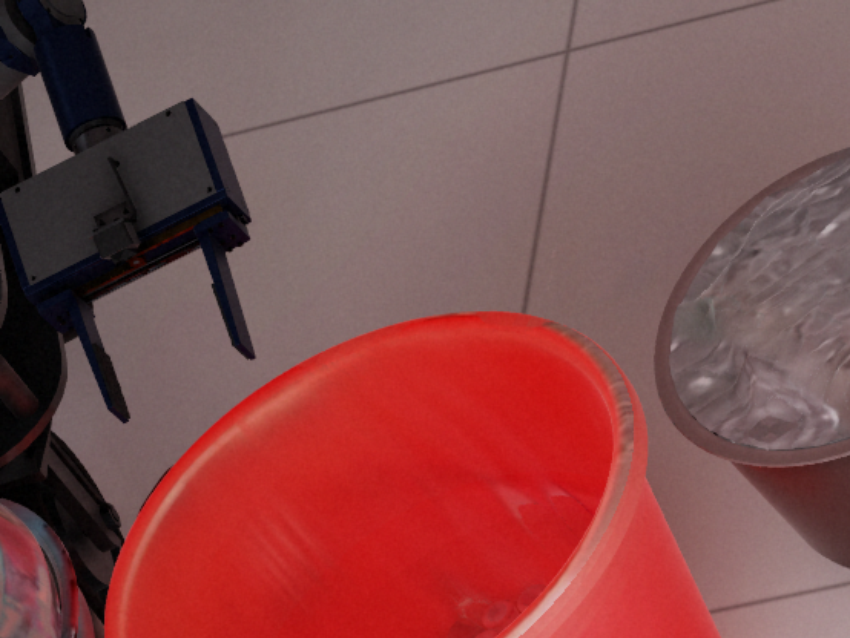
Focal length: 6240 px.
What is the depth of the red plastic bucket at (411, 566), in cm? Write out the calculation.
Actual size ≈ 39.6 cm
Edge pixels: (107, 597), (702, 597)
Size in pixels = 702 - 107 = 595 px
Distance from the camera = focal length × actual size / size in pixels = 6240 × 39.6 / 595 = 415.3 cm
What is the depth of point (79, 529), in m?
4.569
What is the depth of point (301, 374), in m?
4.230
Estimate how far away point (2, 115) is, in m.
4.602
